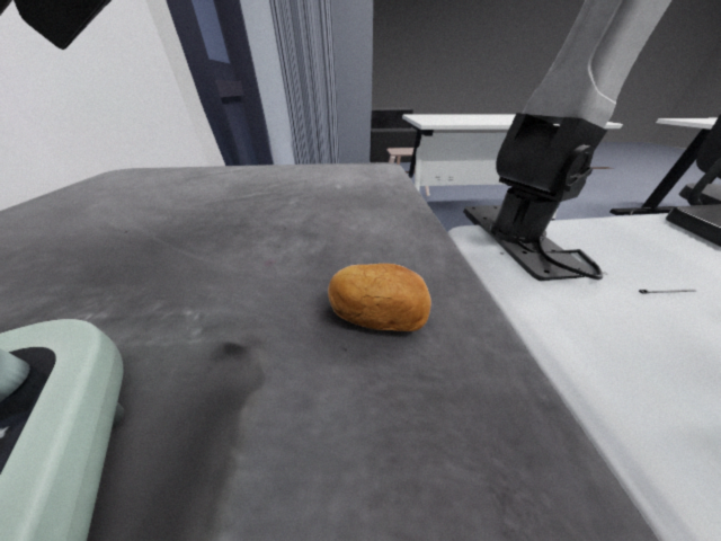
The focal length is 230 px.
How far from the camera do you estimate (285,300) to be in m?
0.246

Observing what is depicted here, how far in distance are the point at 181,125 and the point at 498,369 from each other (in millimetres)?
1291

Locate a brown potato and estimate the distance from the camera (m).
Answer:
(356,300), 0.189 m

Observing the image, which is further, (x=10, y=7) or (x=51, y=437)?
(x=10, y=7)

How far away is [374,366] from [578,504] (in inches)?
5.21

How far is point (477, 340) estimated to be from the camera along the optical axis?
207mm

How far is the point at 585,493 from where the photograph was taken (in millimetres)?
129

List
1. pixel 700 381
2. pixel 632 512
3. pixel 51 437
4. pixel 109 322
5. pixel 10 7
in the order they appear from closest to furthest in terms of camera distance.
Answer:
pixel 51 437 < pixel 632 512 < pixel 700 381 < pixel 109 322 < pixel 10 7

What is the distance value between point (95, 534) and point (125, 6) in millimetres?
1245

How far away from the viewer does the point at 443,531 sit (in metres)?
0.118

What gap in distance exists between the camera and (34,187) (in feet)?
1.572

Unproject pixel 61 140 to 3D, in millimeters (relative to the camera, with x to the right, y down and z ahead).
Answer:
(-678, -295, 529)

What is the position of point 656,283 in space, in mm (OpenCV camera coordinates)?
(322, 14, 254)

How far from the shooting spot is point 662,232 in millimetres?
332

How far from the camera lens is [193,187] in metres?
0.521

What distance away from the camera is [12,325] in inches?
8.70

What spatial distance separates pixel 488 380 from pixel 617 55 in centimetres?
29.8

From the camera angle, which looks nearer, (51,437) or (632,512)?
(51,437)
